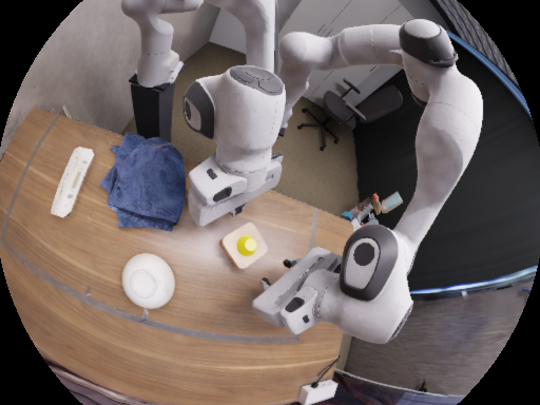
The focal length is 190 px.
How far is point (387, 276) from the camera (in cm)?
20.1
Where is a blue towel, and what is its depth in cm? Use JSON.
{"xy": [136, 171], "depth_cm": 38.6}
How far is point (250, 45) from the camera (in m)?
0.246
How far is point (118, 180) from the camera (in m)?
0.377
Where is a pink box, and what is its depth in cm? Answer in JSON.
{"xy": [235, 257], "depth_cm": 44.6}
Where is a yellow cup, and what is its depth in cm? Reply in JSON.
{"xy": [246, 250], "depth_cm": 43.7}
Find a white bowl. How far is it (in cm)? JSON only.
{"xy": [140, 276], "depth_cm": 32.1}
